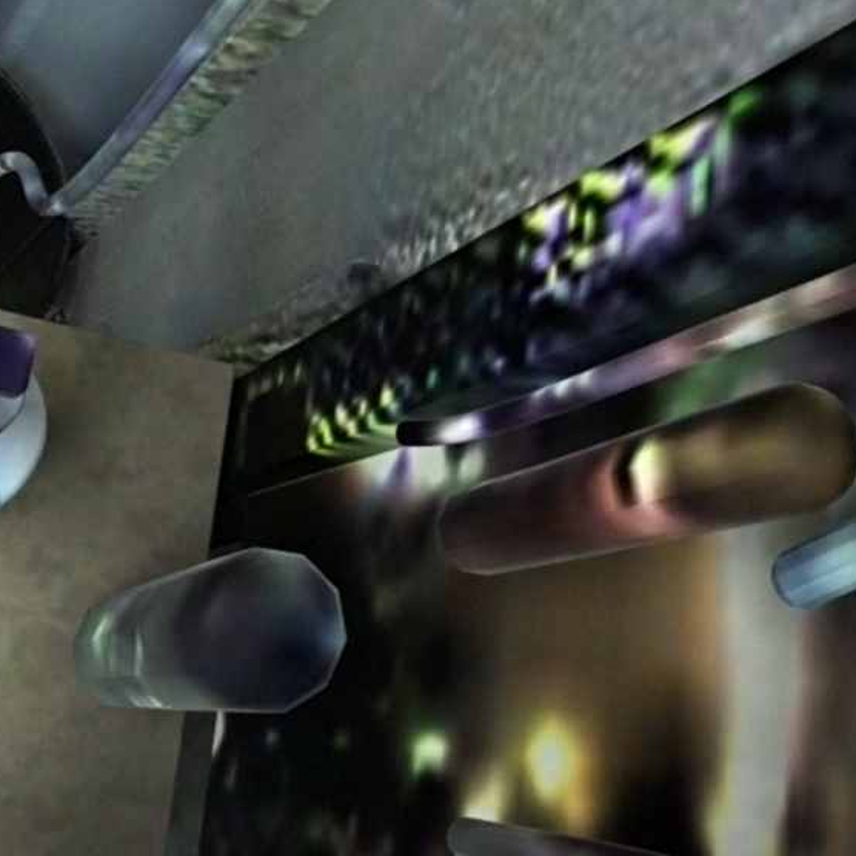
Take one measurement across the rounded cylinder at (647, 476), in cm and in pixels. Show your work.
True span: about 1.7 cm
Edge pixels: (638, 430), (660, 541)
Span in pixels = sqrt((660 - 638)^2 + (541 - 430)^2) = 113 px
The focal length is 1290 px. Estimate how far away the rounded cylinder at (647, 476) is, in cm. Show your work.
Distance = focal length * true span / span in pixels = 1290 * 1.7 / 113 = 19.4 cm
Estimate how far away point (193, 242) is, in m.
0.679
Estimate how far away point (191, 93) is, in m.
0.671
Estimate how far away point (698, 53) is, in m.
0.337
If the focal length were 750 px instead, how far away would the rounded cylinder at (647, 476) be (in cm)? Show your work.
Distance = focal length * true span / span in pixels = 750 * 1.7 / 113 = 11.3 cm
